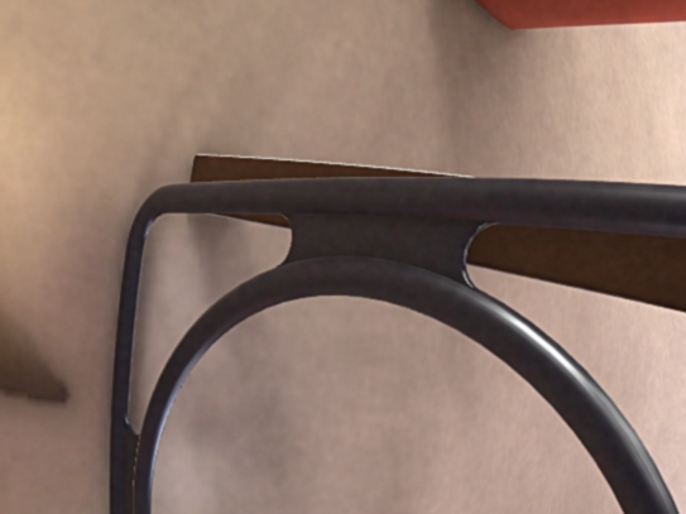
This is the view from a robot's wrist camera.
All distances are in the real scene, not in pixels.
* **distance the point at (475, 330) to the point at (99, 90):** 23 cm
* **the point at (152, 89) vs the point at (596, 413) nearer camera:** the point at (596, 413)
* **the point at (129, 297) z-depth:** 30 cm
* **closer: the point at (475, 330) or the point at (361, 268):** the point at (475, 330)
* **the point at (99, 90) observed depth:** 29 cm
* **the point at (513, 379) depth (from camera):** 55 cm
